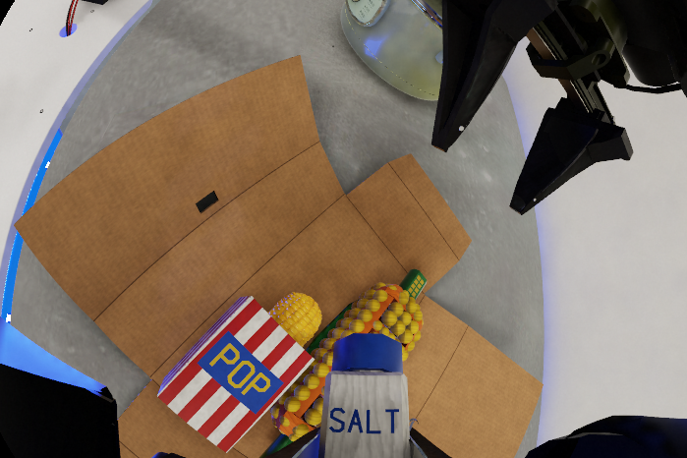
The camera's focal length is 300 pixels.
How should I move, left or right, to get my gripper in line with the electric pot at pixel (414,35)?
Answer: Right.
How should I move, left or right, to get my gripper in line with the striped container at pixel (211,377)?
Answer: Left.
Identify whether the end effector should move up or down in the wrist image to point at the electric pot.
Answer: Up.
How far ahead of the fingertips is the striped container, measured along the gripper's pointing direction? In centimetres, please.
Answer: 4.3cm.
